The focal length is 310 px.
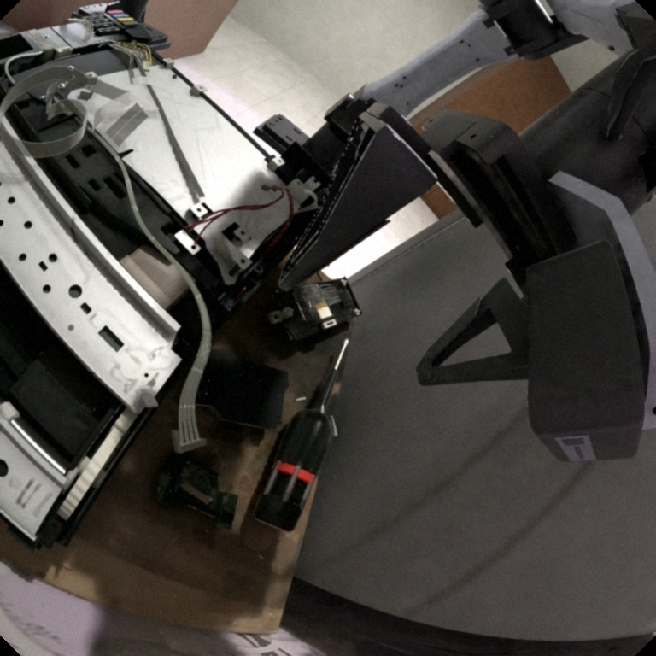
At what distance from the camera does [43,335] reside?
0.126 metres

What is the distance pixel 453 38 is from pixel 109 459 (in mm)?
470

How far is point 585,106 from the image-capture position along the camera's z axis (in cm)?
6.4

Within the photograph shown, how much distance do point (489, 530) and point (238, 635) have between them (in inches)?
9.00

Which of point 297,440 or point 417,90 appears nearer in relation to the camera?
point 297,440

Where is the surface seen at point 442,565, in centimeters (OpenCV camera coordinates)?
(7.8, 16.2, 15.7)

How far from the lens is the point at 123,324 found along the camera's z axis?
0.150 metres

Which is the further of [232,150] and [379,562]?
[232,150]

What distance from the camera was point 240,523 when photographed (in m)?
0.214

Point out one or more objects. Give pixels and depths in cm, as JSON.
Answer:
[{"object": "black printer carriage", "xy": [339, 306], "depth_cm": 35.9}, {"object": "small green circuit board", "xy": [198, 482], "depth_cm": 19.6}, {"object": "dark plastic cover", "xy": [252, 383], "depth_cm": 25.2}, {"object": "thin grey strip", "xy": [177, 148], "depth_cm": 19.9}]

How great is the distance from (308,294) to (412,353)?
126mm

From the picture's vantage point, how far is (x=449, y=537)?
16.9 cm

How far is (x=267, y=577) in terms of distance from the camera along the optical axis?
0.676 feet

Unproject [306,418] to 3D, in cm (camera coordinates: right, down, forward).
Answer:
(-1.9, 7.8, 25.6)

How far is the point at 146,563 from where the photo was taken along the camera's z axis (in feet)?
0.499

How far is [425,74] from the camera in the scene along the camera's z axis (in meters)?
0.262

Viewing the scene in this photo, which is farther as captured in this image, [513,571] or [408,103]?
[408,103]

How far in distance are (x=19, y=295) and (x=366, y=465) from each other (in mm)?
313
